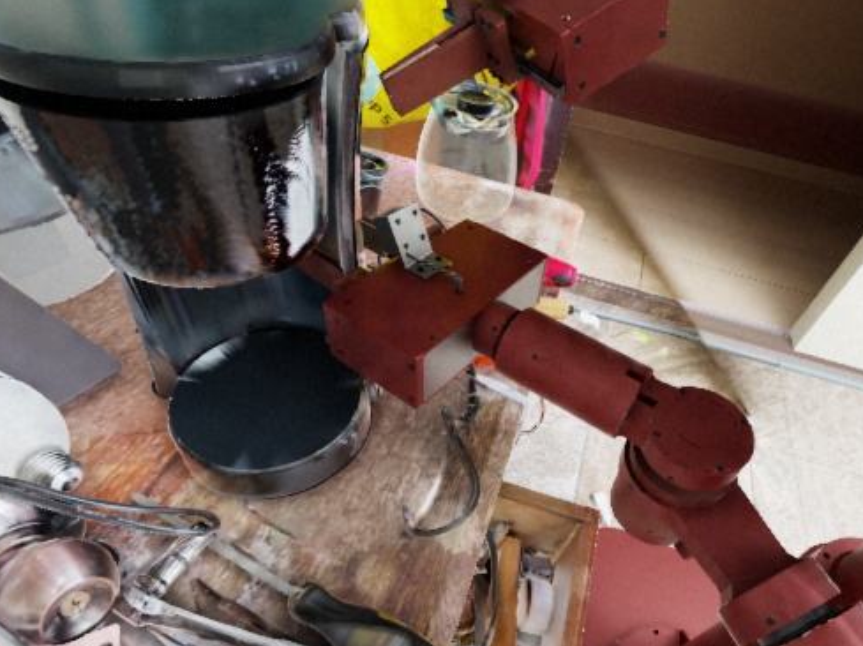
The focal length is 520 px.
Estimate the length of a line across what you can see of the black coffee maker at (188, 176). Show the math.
Real span ≈ 14.6 cm
Edge pixels: (85, 234), (365, 79)
Apparent span = sqrt((365 - 85)^2 + (234 - 79)^2) = 320 px
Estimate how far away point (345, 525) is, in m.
0.365
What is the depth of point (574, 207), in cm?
70.5
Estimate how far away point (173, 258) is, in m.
0.222
